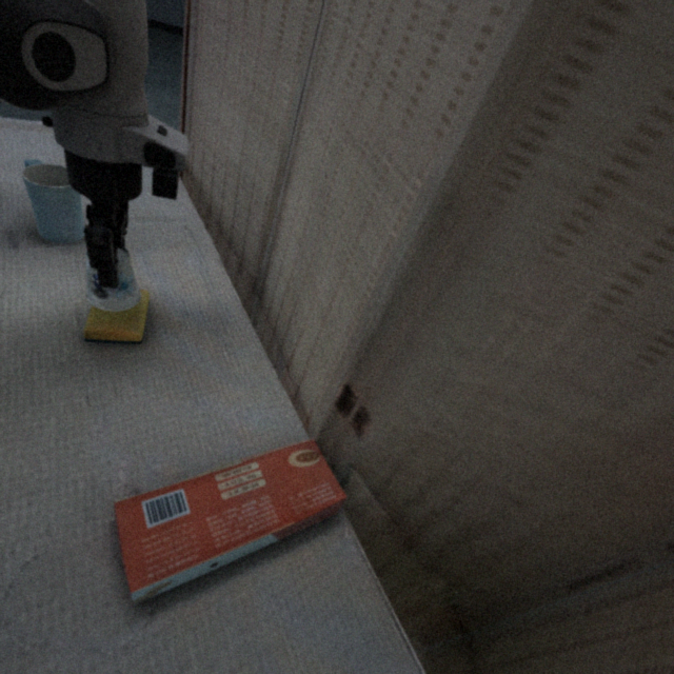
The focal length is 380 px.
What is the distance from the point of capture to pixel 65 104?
0.326 m

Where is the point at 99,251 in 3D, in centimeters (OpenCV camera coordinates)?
(-27.3, -9.8, 44.1)

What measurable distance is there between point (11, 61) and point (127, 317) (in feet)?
1.129

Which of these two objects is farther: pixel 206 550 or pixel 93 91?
pixel 206 550

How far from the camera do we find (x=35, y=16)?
0.878ft

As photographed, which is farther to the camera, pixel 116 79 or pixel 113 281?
pixel 113 281

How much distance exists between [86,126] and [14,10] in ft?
0.386

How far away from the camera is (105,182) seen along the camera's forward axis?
0.418 meters

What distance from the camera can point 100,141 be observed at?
0.385 metres

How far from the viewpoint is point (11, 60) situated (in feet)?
0.891

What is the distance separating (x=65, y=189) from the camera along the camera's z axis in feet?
1.991

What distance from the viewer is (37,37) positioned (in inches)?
10.83

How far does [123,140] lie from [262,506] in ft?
1.341

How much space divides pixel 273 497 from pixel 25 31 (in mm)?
448

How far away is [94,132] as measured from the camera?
1.239 ft

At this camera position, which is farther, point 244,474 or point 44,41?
point 244,474

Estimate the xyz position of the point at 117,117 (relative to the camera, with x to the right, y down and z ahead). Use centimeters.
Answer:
(-21.6, -21.6, 37.8)

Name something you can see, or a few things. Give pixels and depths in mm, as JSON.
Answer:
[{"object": "orange cardboard box", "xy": [272, 498], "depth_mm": 427}]
